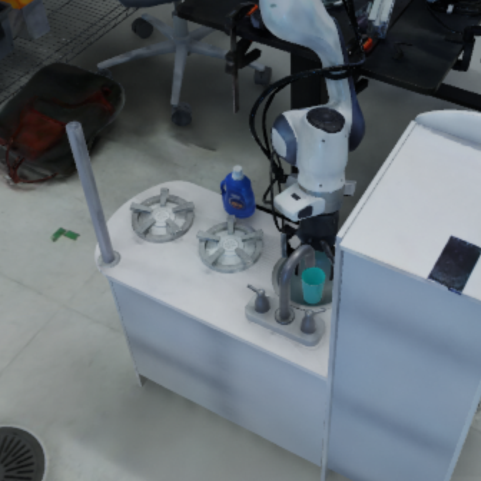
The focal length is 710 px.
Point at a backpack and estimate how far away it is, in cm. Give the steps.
Location: (53, 108)
Edge pixels: (9, 177), (89, 71)
Span in pixels = sqrt((89 - 9)^2 + (177 - 71)^2) = 133 px
Real span: about 43.0 cm
Distance = focal length * real span / span in pixels = 710 * 43.0 / 133 = 229.5 cm
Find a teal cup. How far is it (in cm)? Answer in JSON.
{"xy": [315, 295], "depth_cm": 143.3}
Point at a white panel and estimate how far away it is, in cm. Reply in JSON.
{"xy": [460, 122], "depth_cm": 113.2}
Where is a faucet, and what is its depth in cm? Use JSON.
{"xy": [291, 261], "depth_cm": 124.6}
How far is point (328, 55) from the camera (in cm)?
129.6
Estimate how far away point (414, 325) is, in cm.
106.6
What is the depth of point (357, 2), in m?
1.552
